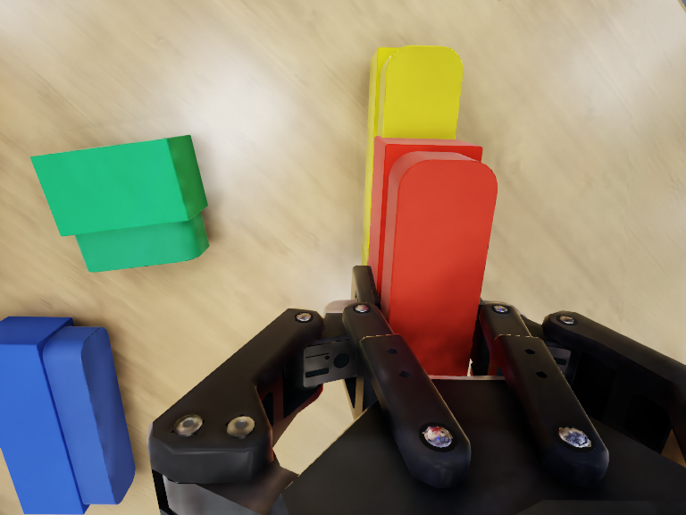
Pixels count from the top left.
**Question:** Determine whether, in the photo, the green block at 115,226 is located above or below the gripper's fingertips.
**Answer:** Above

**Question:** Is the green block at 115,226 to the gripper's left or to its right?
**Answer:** Left

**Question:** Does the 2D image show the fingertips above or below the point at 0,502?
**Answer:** Above

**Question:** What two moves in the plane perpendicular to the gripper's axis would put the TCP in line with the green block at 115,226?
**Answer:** 13.5 cm left, then 2.0 cm up

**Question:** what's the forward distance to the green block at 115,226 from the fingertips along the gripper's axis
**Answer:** 2.9 cm

